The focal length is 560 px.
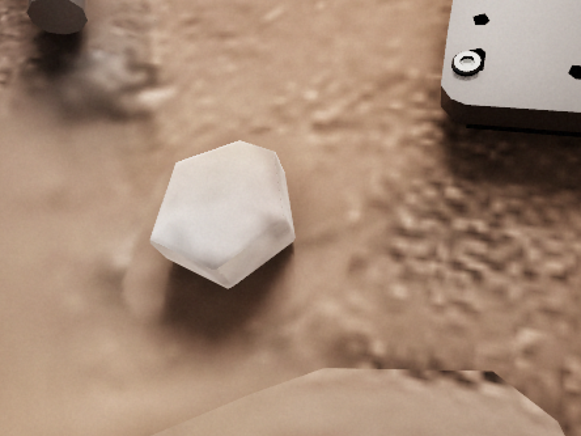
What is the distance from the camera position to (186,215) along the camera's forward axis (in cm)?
16.8

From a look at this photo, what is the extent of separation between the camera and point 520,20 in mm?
179

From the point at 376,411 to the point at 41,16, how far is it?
0.20m

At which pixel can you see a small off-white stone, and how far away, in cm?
(236, 232), 16.3 cm

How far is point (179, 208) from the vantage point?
0.557 ft

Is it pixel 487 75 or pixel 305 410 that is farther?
pixel 487 75

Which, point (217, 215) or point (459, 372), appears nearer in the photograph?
point (459, 372)

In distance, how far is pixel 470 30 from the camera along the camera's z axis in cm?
18.1

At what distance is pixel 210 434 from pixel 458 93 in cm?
12.0

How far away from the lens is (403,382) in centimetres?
12.7

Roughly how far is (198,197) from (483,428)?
0.328 feet

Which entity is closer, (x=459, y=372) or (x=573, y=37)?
(x=459, y=372)

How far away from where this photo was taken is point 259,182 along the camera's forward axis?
6.65 inches

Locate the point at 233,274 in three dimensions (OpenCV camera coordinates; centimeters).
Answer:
(-1.7, 1.7, 16.9)

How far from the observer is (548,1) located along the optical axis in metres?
0.18

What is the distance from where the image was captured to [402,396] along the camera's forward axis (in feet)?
0.41

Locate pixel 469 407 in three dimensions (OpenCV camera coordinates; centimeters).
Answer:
(3.8, 4.0, 11.9)
